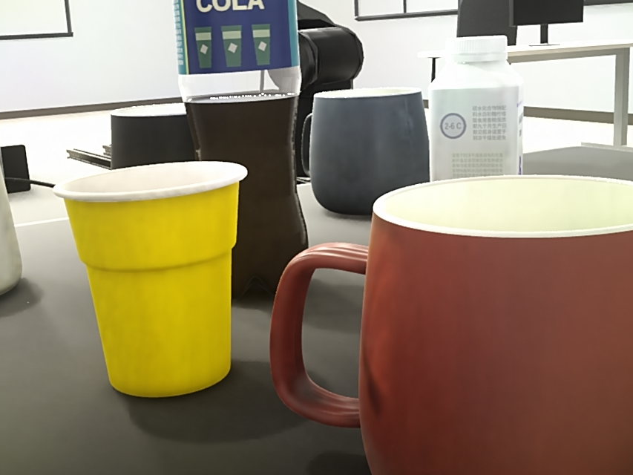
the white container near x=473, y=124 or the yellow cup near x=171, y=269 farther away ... The white container.
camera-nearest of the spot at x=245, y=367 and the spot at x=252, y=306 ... The spot at x=245, y=367.
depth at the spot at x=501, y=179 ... 268 mm.
